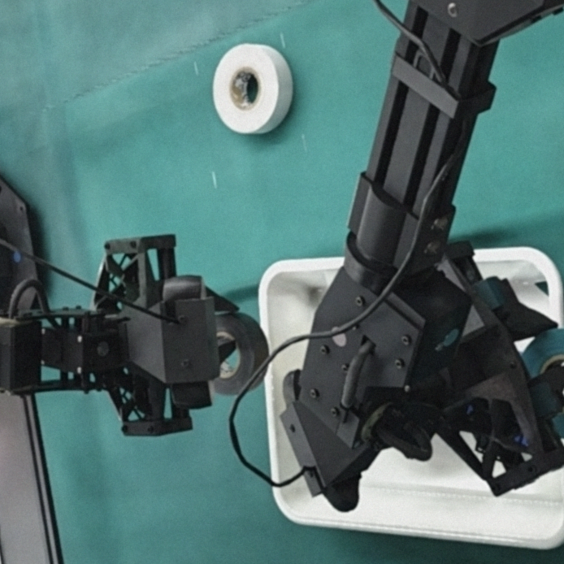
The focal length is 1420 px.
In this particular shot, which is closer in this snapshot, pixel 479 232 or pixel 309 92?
pixel 479 232

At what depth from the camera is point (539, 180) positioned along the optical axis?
3.502ft

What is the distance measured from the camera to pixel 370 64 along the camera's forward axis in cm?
116.4

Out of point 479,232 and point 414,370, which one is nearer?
point 414,370

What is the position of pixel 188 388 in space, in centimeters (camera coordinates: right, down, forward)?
(-6.4, 7.3, 97.2)

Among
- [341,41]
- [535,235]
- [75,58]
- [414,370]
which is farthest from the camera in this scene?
[75,58]

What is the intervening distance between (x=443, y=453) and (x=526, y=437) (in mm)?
338

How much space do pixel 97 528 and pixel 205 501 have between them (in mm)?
156

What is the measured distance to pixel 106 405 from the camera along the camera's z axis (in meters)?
1.427

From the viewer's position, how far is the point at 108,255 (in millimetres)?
1079

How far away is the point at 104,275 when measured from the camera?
42.57 inches

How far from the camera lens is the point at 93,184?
54.99 inches

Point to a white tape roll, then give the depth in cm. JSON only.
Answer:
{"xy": [249, 56], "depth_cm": 122.4}

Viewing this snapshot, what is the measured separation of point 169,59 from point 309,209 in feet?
0.713

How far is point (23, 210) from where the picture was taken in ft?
4.786

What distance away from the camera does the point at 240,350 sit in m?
1.135

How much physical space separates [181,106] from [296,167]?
0.150 meters

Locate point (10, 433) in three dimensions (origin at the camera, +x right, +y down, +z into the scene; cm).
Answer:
(-29.6, 16.5, 154.6)
